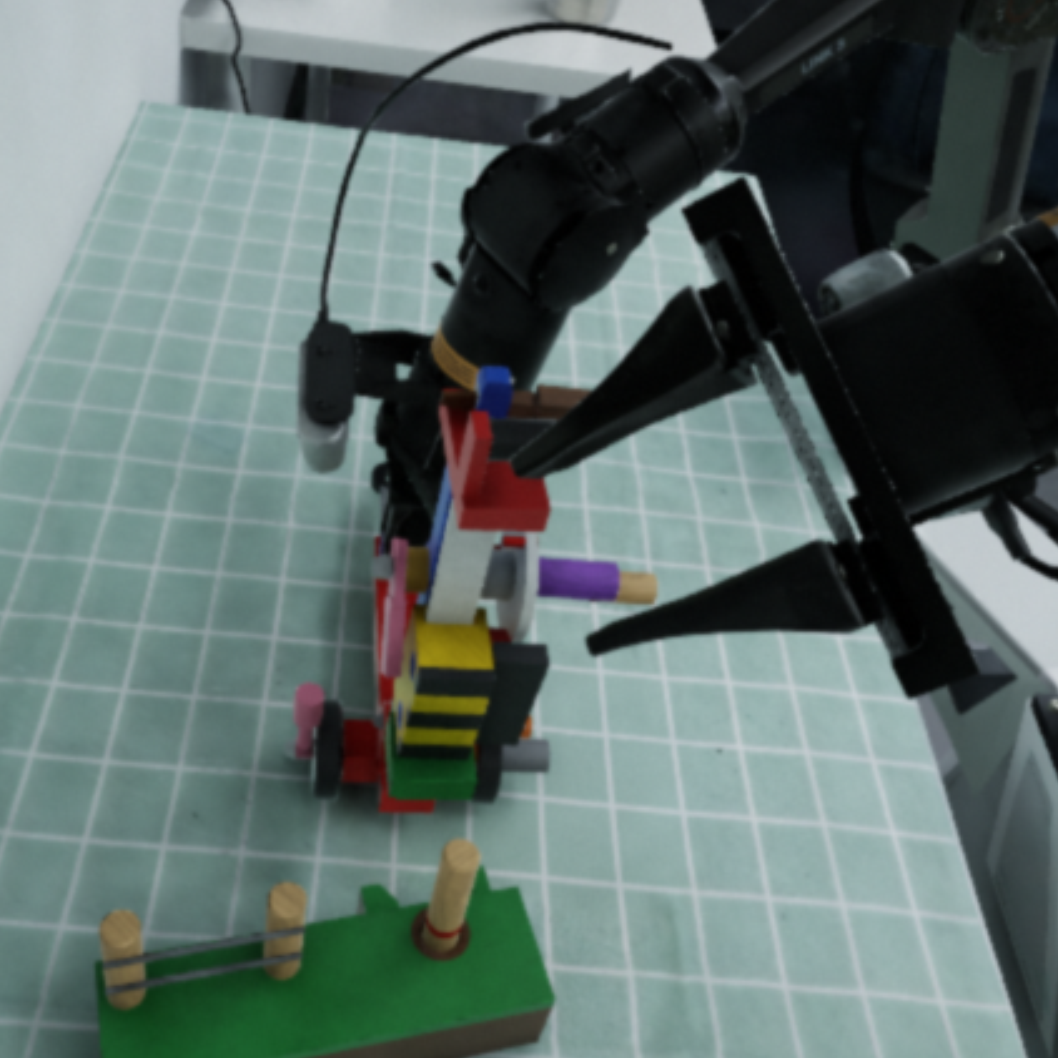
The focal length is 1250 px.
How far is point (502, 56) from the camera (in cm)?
135.9
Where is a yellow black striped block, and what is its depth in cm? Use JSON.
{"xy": [427, 700], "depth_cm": 52.4}
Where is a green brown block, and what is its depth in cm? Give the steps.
Position in the image: (419, 1014)
Edge pixels: (98, 1023), (538, 949)
Apparent span = √((538 − 98)² + (1023 − 949)²) = 446 px
Physical span ≈ 19.1 cm
Depth = focal length × physical span ÷ apparent span = 1250 × 19.1 ÷ 446 = 53.5 cm
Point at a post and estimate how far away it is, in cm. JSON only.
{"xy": [452, 886], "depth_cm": 52.0}
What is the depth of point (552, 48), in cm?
138.9
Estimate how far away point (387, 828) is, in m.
0.654
